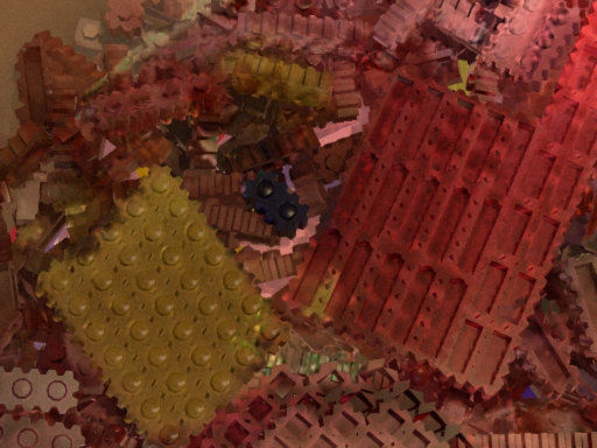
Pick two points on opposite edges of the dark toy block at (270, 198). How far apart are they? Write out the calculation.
True span: about 1.6 cm
Opposite edges: (251, 179), (301, 229)
Span in pixels = sqrt((301 - 251)^2 + (229 - 179)^2) = 71 px
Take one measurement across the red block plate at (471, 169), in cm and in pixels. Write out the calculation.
True span: about 5.2 cm
Opposite edges: (365, 123), (573, 214)
Span in pixels = sqrt((573 - 365)^2 + (214 - 123)^2) = 227 px
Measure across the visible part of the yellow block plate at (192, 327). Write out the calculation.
True span: about 5.1 cm
Opposite edges: (94, 223), (229, 401)
Span in pixels = sqrt((229 - 94)^2 + (401 - 223)^2) = 223 px
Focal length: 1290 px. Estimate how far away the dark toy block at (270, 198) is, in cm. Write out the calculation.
Depth = focal length * true span / span in pixels = 1290 * 1.6 / 71 = 29.1 cm
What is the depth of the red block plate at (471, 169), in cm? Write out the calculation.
Depth = focal length * true span / span in pixels = 1290 * 5.2 / 227 = 29.6 cm
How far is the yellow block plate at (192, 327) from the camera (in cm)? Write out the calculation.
Depth = focal length * true span / span in pixels = 1290 * 5.1 / 223 = 29.5 cm
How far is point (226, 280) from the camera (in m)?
0.288
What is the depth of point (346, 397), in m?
0.282
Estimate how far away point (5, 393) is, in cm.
27.6
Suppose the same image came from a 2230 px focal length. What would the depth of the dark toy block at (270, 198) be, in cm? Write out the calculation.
Depth = focal length * true span / span in pixels = 2230 * 1.6 / 71 = 50.3 cm
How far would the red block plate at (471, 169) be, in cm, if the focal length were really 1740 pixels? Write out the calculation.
Depth = focal length * true span / span in pixels = 1740 * 5.2 / 227 = 39.9 cm
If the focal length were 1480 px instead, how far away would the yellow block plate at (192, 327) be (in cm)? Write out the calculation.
Depth = focal length * true span / span in pixels = 1480 * 5.1 / 223 = 33.8 cm
